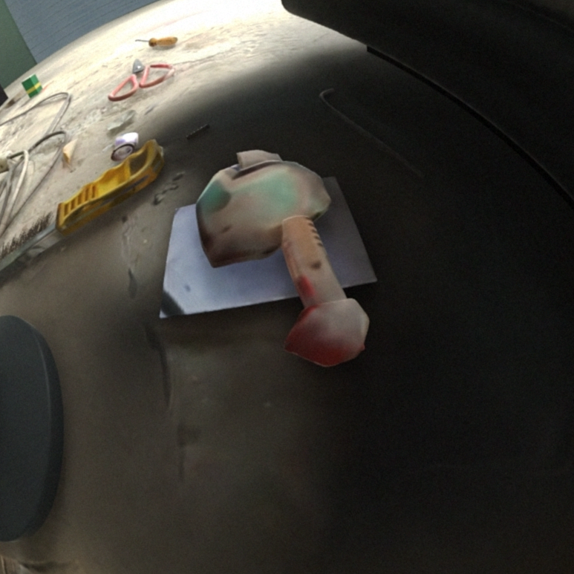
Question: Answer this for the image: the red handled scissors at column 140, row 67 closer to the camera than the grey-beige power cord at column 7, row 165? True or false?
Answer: False.

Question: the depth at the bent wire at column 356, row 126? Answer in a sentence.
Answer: The bent wire at column 356, row 126 sits about 19.7 cm away.

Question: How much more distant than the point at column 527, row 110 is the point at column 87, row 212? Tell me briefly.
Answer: 9.9 cm more distance.

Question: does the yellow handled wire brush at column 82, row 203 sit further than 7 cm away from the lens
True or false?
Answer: True.

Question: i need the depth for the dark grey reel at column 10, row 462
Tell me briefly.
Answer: Somewhere near 9.4 cm.

